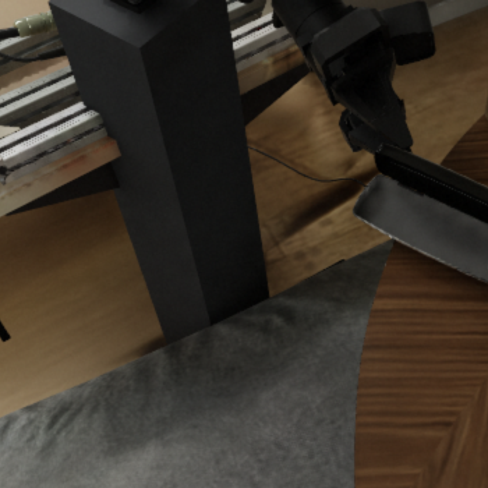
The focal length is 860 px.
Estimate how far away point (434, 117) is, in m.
2.198
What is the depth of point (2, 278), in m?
1.971
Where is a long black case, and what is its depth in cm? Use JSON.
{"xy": [477, 229], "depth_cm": 75.7}
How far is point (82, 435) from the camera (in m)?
1.221
